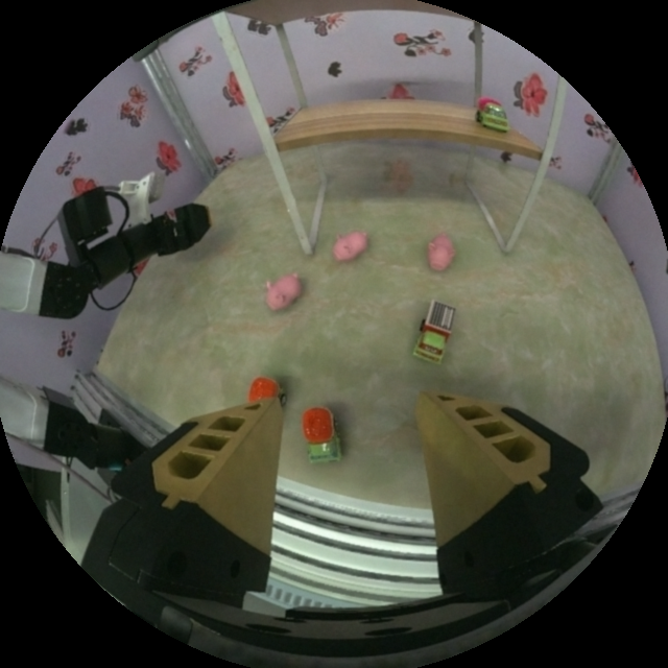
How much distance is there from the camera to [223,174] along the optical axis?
53.4 cm

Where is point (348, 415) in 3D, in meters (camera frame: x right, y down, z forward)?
(0.013, 0.078, 0.215)

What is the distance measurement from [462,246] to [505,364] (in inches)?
6.66

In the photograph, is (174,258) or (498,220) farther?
(174,258)

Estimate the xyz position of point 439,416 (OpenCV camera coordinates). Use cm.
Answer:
(3.5, 2.7, 7.0)

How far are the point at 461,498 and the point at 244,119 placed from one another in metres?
0.808

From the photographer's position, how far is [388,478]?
0.601 feet

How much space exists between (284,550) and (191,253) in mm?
484

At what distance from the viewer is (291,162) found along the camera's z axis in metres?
0.473

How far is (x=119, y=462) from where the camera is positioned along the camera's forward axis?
0.630ft

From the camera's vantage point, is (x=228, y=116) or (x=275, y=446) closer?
(x=275, y=446)

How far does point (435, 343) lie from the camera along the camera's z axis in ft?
0.659

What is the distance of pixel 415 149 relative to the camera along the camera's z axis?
16.80 inches

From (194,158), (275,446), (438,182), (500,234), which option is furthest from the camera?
(194,158)

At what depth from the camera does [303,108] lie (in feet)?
0.831

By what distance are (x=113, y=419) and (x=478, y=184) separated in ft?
2.541

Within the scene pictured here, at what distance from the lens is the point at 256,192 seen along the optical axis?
0.428m
